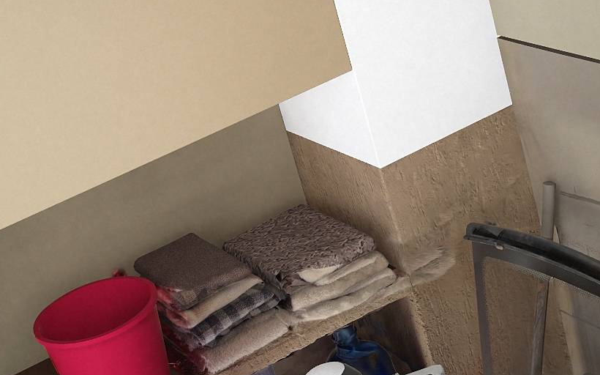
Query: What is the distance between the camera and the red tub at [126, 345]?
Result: ~8.1 feet
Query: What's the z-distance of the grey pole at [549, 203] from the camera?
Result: ~9.0 feet
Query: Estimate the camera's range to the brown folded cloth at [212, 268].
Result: ~8.6 feet
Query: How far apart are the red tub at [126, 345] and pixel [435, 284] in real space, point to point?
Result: ~2.0 feet
